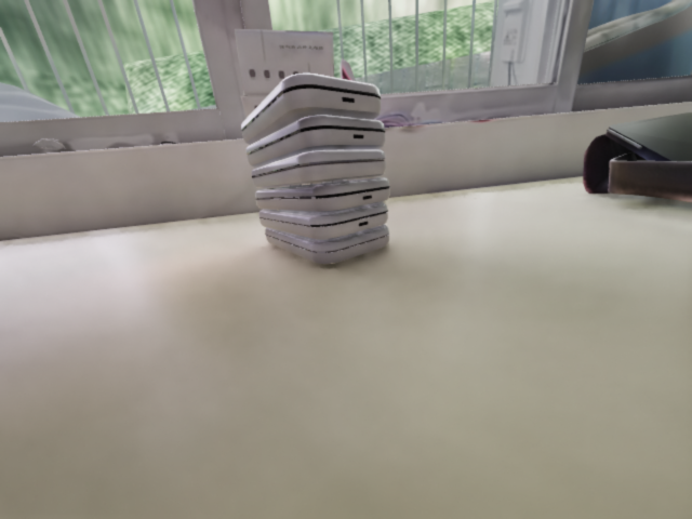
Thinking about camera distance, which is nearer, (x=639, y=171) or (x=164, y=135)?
(x=639, y=171)

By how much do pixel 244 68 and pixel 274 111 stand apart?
311 millimetres

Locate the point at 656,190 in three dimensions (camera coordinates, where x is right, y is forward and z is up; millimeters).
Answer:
(221, 167, 49)

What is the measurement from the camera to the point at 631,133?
226 millimetres

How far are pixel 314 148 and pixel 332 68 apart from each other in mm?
324

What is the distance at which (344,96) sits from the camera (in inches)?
4.58

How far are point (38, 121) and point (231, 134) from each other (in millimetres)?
355

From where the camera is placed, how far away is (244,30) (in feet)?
1.062

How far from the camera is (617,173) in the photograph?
0.649ft

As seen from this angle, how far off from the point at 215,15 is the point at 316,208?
565mm

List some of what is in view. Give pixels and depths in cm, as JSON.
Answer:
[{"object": "white rounded slab", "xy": [305, 159], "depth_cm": 11.6}]

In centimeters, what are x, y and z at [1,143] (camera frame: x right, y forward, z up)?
(-67.1, 45.7, 22.6)

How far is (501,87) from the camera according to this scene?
518 millimetres

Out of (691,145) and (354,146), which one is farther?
(691,145)

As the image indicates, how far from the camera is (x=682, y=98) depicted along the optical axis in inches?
23.76

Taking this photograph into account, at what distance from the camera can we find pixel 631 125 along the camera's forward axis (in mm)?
237

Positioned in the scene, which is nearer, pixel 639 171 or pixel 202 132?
pixel 639 171

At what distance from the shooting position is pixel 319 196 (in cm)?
12.5
